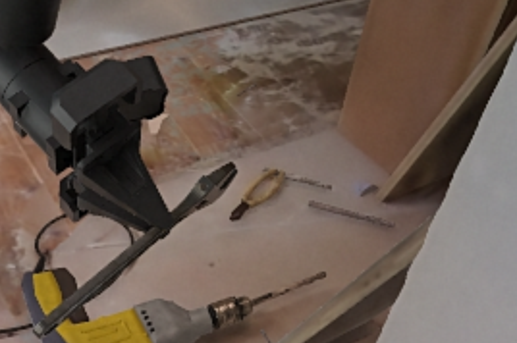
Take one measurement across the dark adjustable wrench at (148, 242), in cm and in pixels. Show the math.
Actual span: about 19.5 cm
Edge pixels: (40, 338), (235, 165)
Apparent span = sqrt((235 - 40)^2 + (338 - 165)^2) = 261 px
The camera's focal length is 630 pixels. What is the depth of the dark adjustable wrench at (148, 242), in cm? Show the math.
Depth = focal length * actual span / apparent span = 630 * 19.5 / 261 = 47.1 cm
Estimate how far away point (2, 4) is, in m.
0.414
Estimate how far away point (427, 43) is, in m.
1.062
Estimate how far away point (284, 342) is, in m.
0.794
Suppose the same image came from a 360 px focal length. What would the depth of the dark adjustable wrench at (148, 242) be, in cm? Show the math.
Depth = focal length * actual span / apparent span = 360 * 19.5 / 261 = 26.9 cm
